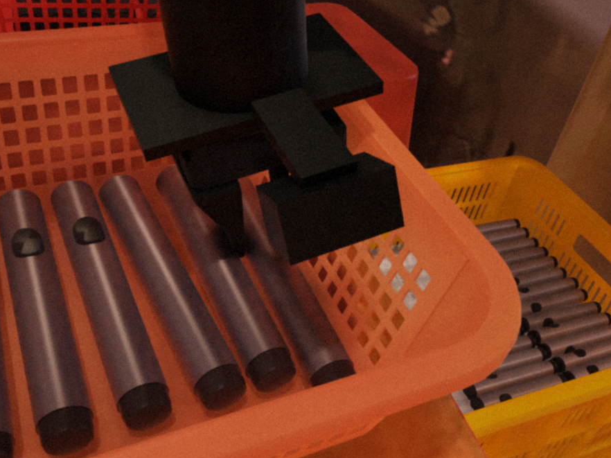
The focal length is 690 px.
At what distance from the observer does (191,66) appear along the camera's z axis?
0.27m

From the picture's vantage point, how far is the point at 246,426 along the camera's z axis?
19.5cm

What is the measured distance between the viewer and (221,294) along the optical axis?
326 millimetres

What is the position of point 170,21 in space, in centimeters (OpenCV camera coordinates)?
(-5.0, -7.7, 25.7)

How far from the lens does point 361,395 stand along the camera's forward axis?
21.0 cm

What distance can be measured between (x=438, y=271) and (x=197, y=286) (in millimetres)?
134

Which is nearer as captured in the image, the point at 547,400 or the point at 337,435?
the point at 337,435

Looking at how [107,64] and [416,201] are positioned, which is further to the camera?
[107,64]

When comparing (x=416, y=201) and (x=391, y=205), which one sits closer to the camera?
(x=391, y=205)

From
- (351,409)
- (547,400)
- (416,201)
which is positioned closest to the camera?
(351,409)

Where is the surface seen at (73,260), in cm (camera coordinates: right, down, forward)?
(-11.2, 1.5, 33.0)

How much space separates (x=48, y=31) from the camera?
331 mm

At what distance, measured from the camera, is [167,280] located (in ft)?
1.06

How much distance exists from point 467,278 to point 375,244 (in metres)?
0.88

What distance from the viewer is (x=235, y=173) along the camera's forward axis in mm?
288

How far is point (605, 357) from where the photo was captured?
0.99 metres

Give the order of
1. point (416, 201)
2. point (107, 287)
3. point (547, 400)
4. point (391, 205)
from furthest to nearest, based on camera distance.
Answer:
point (547, 400), point (107, 287), point (416, 201), point (391, 205)

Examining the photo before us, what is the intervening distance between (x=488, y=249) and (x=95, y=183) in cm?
21.4

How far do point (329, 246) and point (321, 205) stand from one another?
0.048ft

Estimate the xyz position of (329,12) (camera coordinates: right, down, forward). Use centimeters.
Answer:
(4.1, -37.7, 121.2)

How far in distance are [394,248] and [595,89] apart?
491 millimetres

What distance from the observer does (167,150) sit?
0.27 metres

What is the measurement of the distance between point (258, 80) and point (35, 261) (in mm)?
138
